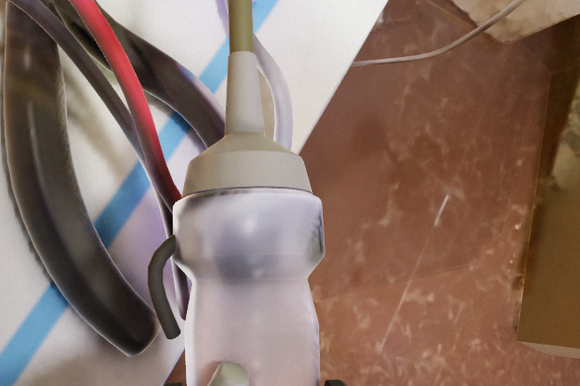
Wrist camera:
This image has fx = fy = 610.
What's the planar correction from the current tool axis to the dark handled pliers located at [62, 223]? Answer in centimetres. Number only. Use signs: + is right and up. -4.7, +0.4
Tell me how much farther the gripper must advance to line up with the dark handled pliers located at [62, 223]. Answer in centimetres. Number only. 6.0
